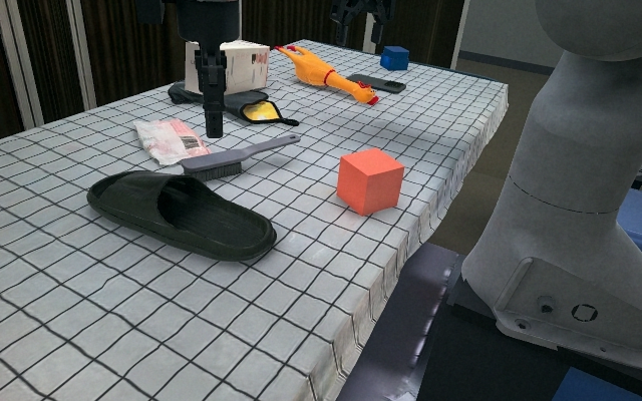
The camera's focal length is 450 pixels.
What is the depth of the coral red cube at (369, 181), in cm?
66.8
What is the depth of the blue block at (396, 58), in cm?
133.4
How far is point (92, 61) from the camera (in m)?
1.496
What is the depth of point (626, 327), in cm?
45.4
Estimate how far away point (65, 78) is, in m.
1.331
